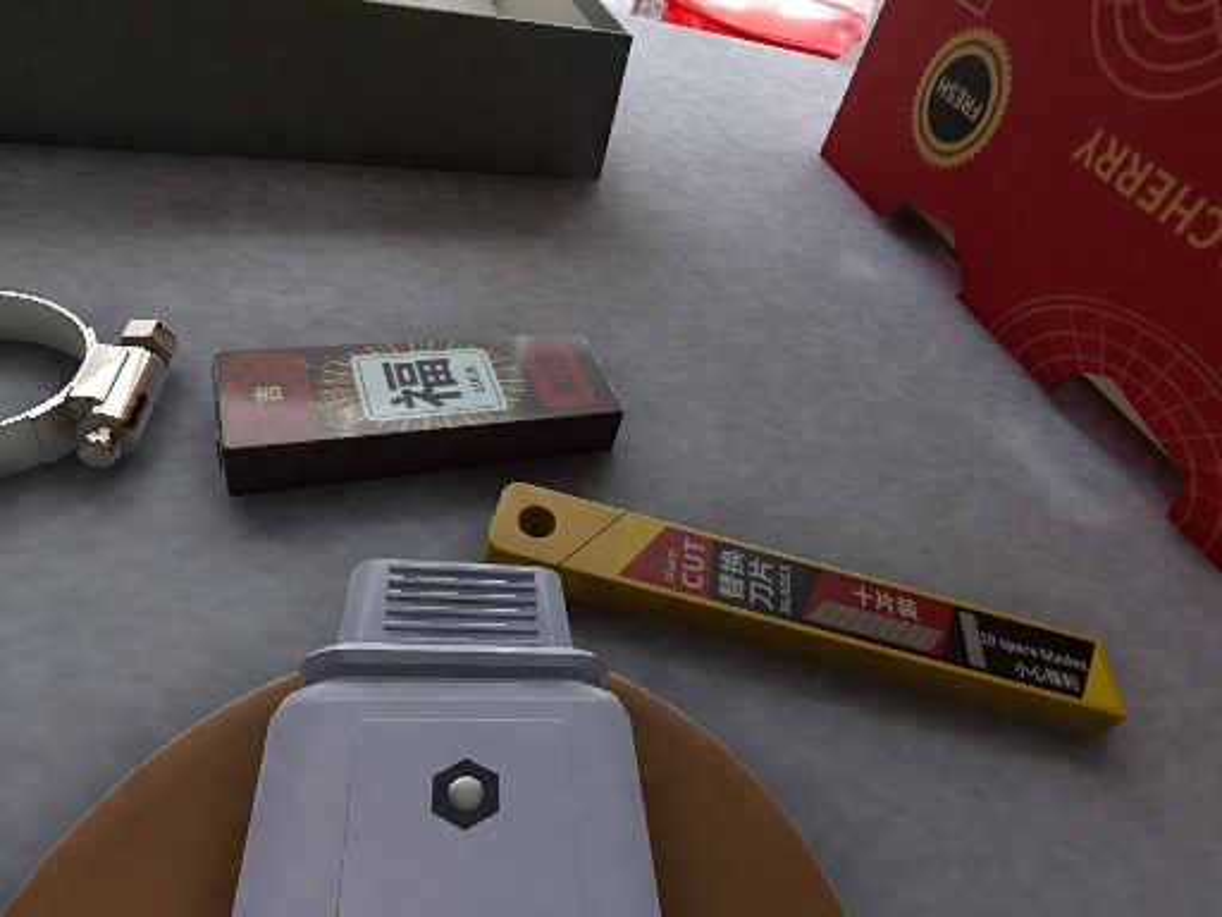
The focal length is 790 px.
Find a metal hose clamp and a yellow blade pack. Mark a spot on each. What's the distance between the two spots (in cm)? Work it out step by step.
Metal hose clamp: at (84, 419), depth ≈ 11.7 cm
Yellow blade pack: at (717, 574), depth ≈ 12.6 cm
Offset in the image plane ≈ 9.8 cm
Depth offset = 12.6 − 11.7 = 0.9 cm
Total distance = √(offset in the image plane² + depth offset²) = √(9.8² + 0.9²) = 9.8 cm
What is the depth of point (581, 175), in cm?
22.6
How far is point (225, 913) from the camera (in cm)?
7.1
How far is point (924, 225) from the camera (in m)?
0.26
